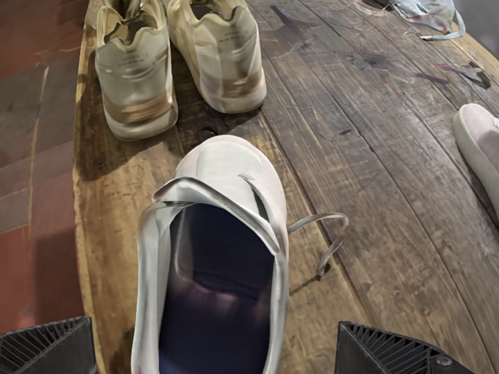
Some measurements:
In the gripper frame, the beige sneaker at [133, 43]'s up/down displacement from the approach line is 209 mm up.
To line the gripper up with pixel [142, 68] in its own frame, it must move 189 mm up.
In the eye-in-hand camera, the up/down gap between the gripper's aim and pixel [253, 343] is 41 mm down.
